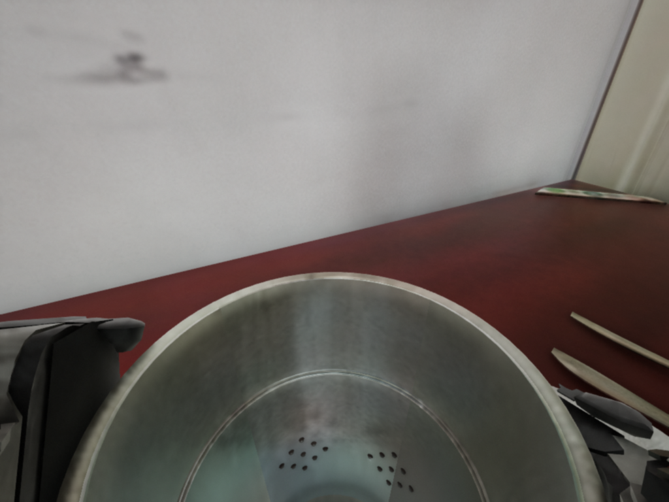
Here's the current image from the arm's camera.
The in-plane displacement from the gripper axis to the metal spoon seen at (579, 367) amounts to 16 centimeters right and 2 centimeters down.
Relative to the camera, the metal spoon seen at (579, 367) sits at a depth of 21 centimeters.
